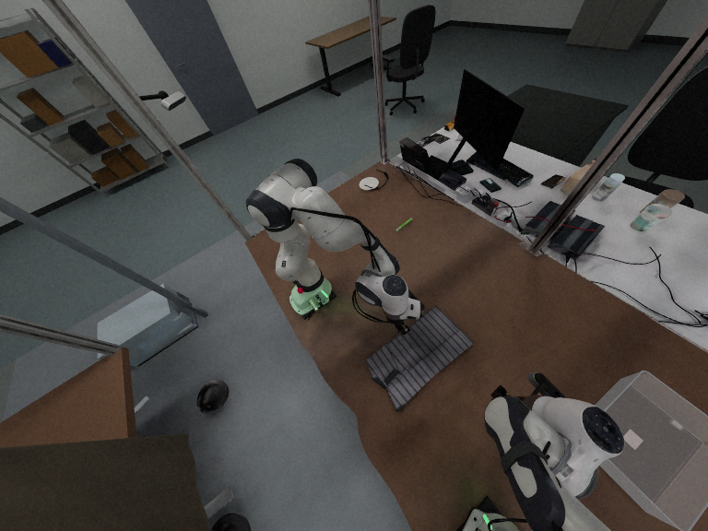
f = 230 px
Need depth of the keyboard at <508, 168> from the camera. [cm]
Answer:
144.8 centimetres.
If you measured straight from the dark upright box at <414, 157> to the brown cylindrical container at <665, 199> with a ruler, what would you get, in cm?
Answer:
123.2 centimetres.
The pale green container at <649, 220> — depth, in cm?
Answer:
106.3 centimetres.
